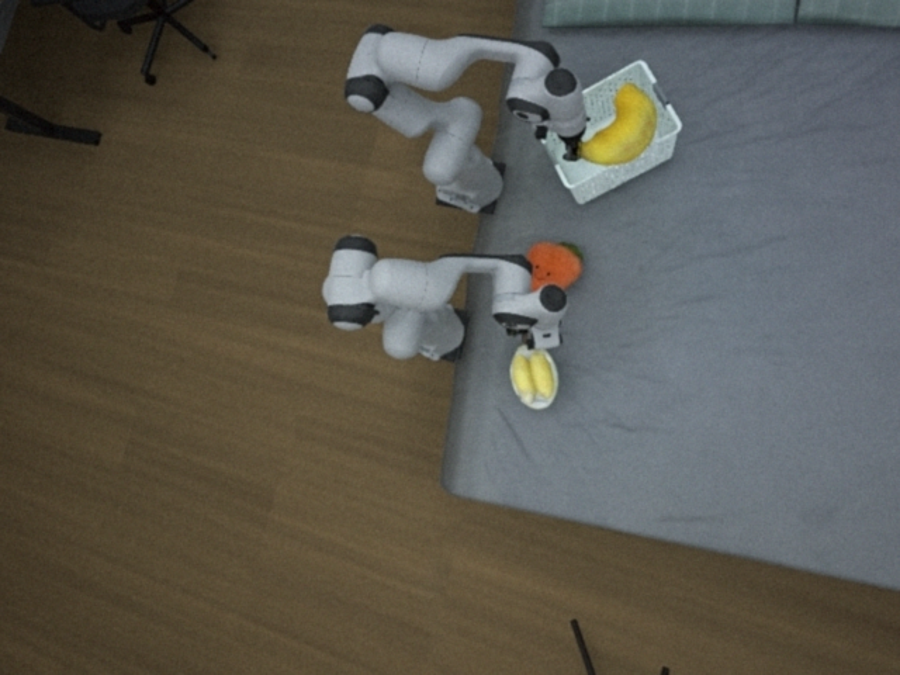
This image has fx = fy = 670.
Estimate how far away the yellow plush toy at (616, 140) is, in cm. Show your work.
True span ≈ 20.9 cm
Opposite edges: (599, 164), (648, 97)
Apparent span = √((648 - 599)² + (164 - 97)²) = 83 px
Depth = focal length × true span / apparent span = 670 × 20.9 / 83 = 168.7 cm
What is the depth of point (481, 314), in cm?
215.6
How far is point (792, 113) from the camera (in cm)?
197.1
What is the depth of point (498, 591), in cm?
253.5
